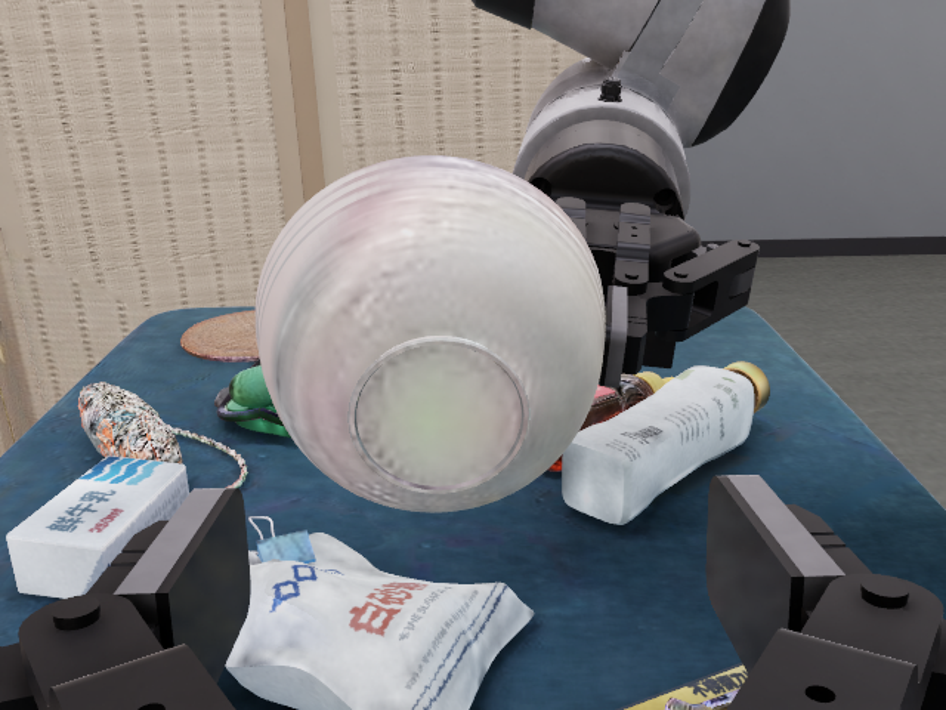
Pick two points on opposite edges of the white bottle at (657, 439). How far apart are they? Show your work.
Physical size ≈ 6.1 cm
Edge pixels: (634, 405), (683, 477)
Apparent size = √((683 − 634)² + (477 − 405)²) = 87 px
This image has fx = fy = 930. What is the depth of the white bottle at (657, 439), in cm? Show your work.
Distance from the camera = focal length × physical size / apparent size = 930 × 6.1 / 87 = 65.2 cm
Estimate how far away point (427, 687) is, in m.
0.432
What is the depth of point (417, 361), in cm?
25.3
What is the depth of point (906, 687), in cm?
7.9
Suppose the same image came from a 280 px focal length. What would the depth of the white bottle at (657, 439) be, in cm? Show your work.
Distance from the camera = focal length × physical size / apparent size = 280 × 6.1 / 87 = 19.6 cm
